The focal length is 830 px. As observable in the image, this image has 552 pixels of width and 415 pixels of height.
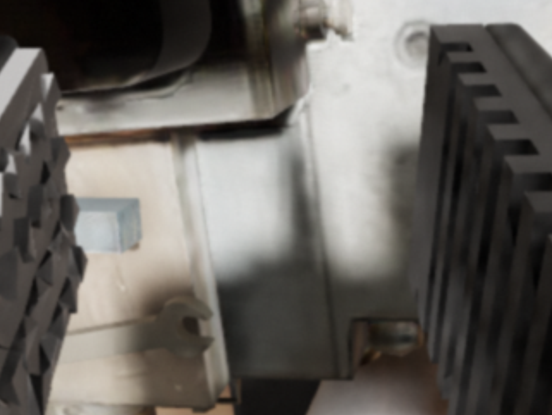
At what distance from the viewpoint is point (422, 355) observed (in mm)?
788

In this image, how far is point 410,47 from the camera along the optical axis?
0.787 ft

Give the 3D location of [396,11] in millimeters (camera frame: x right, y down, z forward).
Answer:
(34, -55, 238)

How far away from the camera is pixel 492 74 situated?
57mm

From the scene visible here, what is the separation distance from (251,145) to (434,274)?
19.5 cm

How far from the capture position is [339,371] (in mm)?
274

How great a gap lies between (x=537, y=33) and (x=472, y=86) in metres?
0.188

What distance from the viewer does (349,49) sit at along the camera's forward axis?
9.62 inches

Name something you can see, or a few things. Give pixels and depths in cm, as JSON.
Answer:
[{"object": "small steel spanner", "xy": [83, 346], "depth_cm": 26.7}]

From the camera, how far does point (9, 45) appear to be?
64 mm

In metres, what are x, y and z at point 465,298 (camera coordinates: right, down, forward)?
(0.013, 0.006, 0.056)

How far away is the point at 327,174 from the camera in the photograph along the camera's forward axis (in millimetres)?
257

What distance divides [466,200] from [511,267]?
1.0cm

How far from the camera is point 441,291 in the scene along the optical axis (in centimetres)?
6.4
